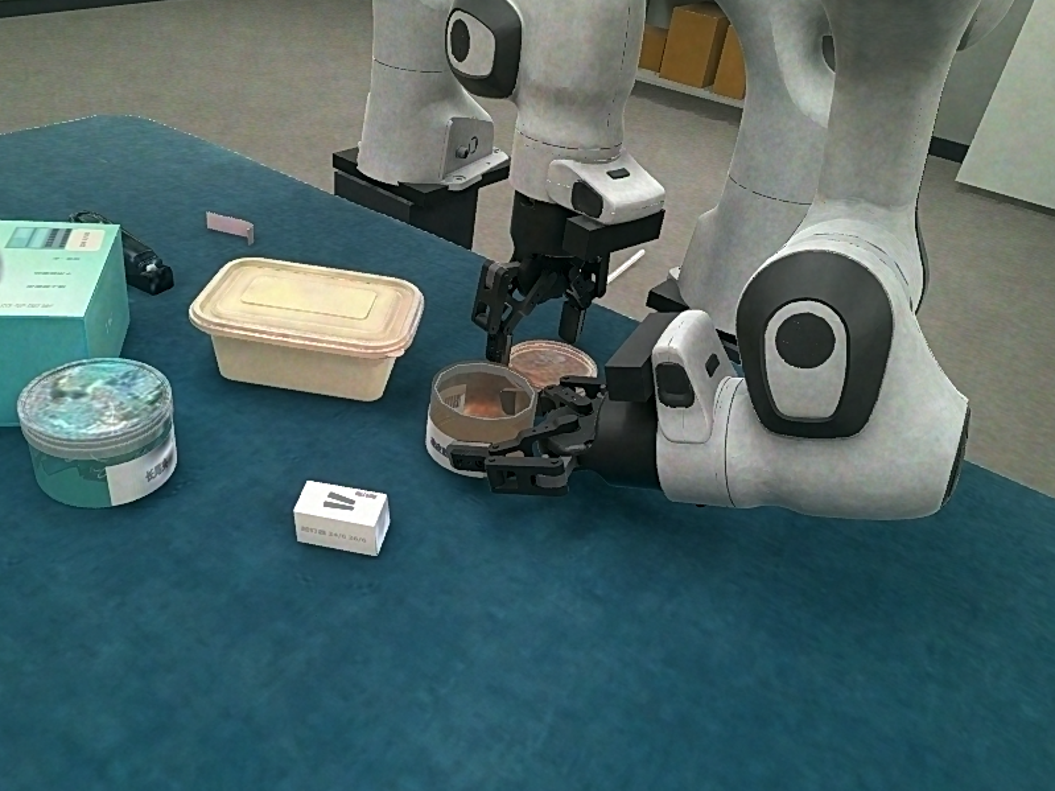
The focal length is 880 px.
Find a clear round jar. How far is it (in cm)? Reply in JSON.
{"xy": [79, 474], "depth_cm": 59.3}
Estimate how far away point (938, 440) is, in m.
0.498
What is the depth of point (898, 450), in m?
0.507
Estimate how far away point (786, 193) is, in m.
0.821
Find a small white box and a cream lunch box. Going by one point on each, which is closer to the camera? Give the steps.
Small white box: pixel (345, 514), depth ≈ 59.4 cm
Cream lunch box: pixel (316, 365), depth ≈ 73.0 cm
Comparison: 59.4 < 73.0
Answer: small white box
